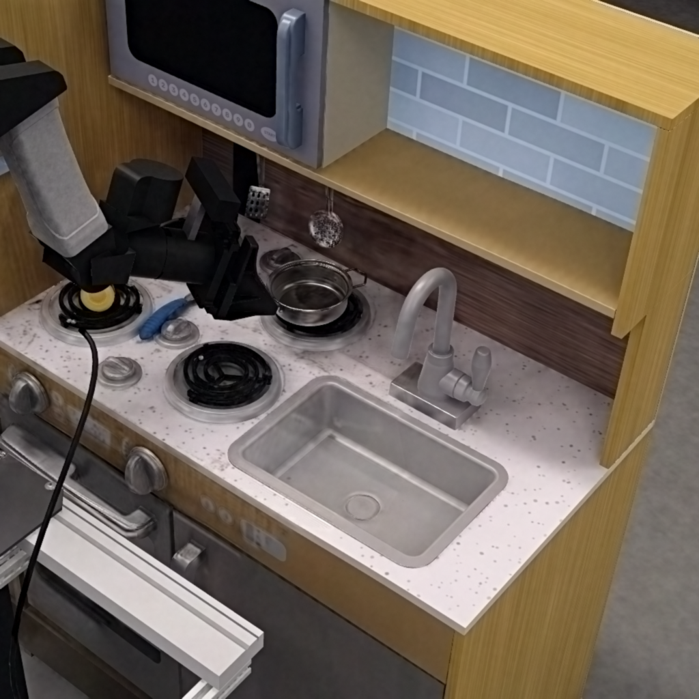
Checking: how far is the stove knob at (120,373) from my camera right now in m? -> About 1.48 m from the camera.
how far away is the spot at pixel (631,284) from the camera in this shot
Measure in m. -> About 1.21 m from the camera.
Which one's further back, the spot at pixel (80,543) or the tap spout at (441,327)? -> That's the tap spout at (441,327).
